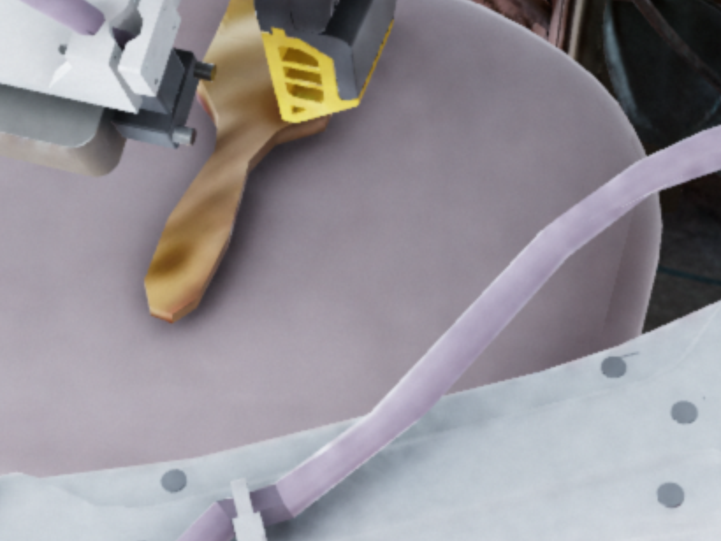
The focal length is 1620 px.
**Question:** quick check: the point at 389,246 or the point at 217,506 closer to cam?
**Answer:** The point at 217,506

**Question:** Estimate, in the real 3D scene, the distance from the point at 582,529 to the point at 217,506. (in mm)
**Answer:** 71 millimeters

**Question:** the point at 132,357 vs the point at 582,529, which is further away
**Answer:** The point at 132,357

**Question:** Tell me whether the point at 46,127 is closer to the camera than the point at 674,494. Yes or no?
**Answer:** No

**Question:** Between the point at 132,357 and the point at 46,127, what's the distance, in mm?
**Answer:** 184 millimeters

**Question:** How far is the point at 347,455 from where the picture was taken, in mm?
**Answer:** 316 millimeters

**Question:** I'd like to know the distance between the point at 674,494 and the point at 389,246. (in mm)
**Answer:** 256 millimeters

